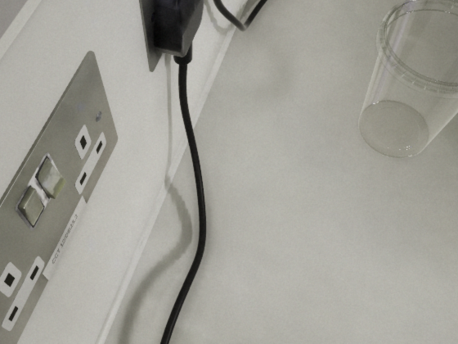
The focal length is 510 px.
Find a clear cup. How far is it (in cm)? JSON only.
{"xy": [424, 48], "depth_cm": 48.3}
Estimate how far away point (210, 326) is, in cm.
43.4
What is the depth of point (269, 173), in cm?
50.6
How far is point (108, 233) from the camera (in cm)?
37.4
